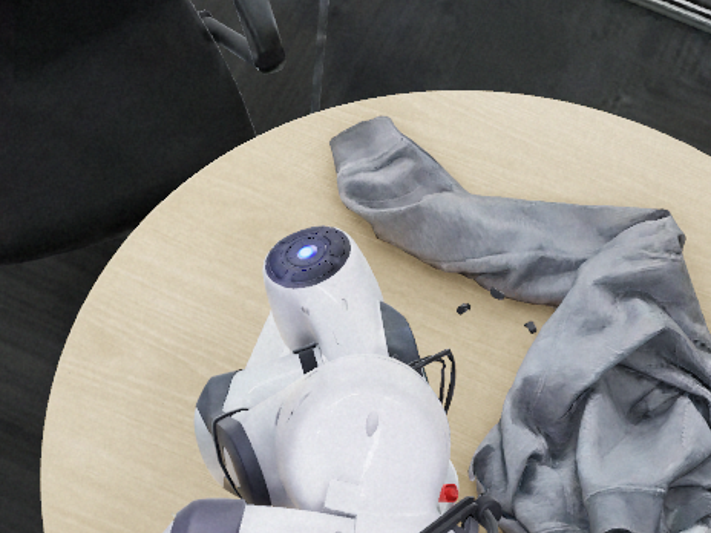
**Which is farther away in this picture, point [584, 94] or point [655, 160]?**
Point [584, 94]

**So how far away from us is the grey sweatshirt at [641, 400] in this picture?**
1.93 m

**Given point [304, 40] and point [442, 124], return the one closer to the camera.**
Point [442, 124]

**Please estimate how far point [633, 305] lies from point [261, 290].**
0.38 m

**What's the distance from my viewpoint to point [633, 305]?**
1.94 m

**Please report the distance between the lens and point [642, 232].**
1.99 m

